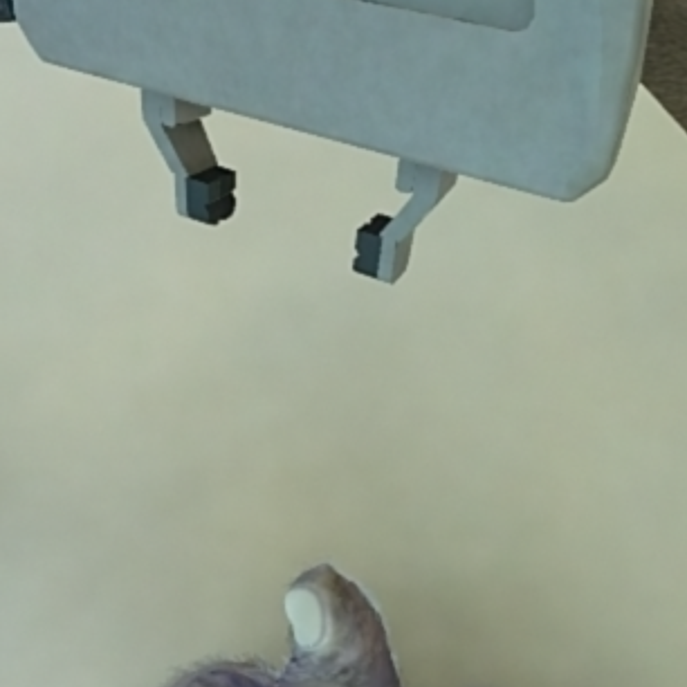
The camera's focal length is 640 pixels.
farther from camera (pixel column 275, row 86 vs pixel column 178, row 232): pixel column 178, row 232
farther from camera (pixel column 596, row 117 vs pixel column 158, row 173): pixel column 158, row 173
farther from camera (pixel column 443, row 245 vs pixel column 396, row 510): pixel column 443, row 245
